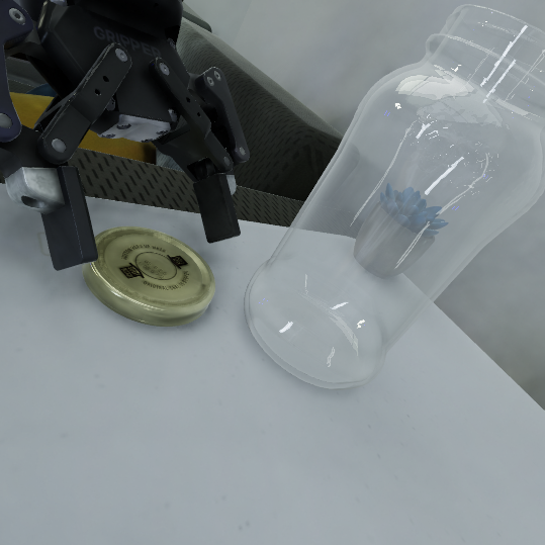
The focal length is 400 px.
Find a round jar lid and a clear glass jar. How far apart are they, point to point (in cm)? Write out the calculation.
Round jar lid: at (170, 292), depth ≈ 19.0 cm
Clear glass jar: at (448, 154), depth ≈ 14.0 cm
Offset across the image ≈ 12.4 cm
Depth offset = 19.0 - 14.0 = 5.0 cm
Distance = √(offset across the image² + depth offset²) = √(12.4² + 5.0²) = 13.4 cm
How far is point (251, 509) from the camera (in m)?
0.136
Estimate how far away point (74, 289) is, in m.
0.175
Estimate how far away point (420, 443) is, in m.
0.206
